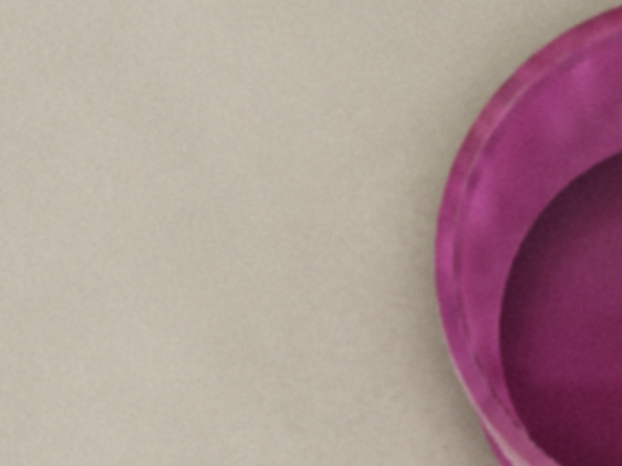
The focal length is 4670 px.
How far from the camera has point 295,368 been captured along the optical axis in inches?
19.99

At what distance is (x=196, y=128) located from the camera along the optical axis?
0.517m

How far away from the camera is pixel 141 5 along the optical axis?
52.2 cm

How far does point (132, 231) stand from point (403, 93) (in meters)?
0.034

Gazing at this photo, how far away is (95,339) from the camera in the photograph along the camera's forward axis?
51.0 cm

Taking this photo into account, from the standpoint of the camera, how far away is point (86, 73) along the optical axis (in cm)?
52.0

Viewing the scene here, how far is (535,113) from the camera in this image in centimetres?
48.5

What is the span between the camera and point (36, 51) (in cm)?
52.1

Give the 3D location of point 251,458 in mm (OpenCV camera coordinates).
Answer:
(-6, 24, 505)

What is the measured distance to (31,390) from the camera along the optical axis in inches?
20.01

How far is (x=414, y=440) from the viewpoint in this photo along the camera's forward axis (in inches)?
19.86

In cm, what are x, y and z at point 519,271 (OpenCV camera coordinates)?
(2.3, 0.4, 50.4)

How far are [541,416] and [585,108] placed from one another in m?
0.034

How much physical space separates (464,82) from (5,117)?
0.167 feet

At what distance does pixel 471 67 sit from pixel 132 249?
4.3 cm

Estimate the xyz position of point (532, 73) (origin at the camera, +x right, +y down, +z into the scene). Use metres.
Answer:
(0.023, -0.016, 0.478)
